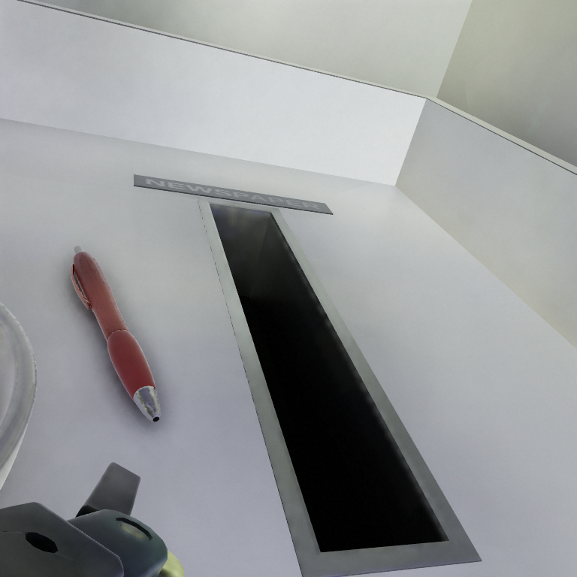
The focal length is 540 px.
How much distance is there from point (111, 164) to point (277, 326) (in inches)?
7.86

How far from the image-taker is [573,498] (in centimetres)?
24.0

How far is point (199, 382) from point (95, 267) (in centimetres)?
8.9

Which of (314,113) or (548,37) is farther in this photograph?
(314,113)

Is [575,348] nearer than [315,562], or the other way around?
[315,562]

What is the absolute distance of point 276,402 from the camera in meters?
0.671

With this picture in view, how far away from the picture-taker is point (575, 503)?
237 mm

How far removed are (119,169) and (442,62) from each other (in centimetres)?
36.7

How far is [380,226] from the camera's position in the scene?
19.25 inches

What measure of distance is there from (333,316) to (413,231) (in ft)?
0.685

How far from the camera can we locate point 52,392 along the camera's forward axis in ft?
0.712

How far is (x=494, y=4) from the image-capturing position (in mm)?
520

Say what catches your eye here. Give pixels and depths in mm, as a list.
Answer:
- red pen [107, 316]: 250 mm

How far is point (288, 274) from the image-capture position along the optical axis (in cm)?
39.4

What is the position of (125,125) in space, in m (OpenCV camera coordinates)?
(-0.156, -0.157, 0.514)

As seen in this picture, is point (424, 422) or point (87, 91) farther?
point (87, 91)

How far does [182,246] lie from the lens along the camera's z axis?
356 mm

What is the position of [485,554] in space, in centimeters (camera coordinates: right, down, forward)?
(7.4, 10.0, 20.1)
